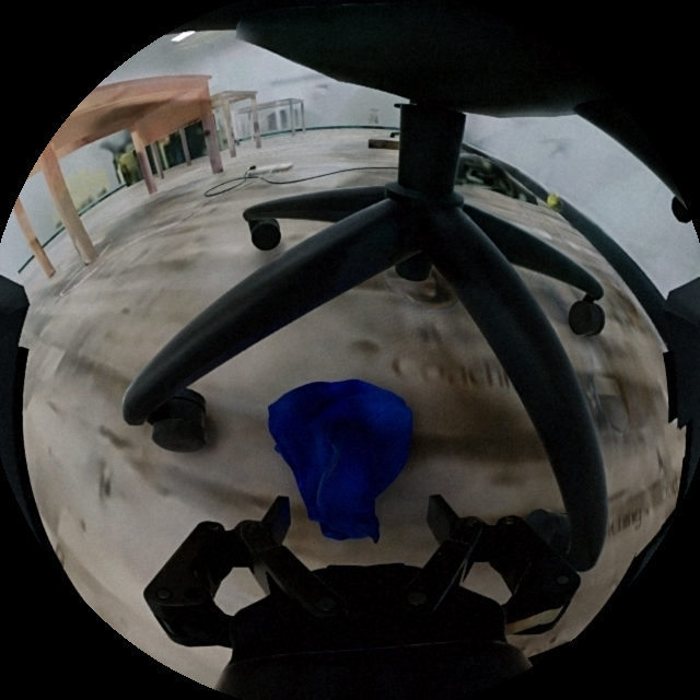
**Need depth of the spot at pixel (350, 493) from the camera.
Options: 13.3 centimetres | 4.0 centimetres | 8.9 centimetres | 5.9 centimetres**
13.3 centimetres

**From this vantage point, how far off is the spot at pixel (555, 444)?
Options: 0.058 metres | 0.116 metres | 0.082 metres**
0.116 metres

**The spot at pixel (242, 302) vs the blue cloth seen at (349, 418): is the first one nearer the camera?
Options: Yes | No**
Yes

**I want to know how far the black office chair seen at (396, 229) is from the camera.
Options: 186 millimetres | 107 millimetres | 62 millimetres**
186 millimetres

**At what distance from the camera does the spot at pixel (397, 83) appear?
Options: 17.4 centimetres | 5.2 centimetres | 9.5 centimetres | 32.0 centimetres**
9.5 centimetres

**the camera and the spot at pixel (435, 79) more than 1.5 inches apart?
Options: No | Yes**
Yes

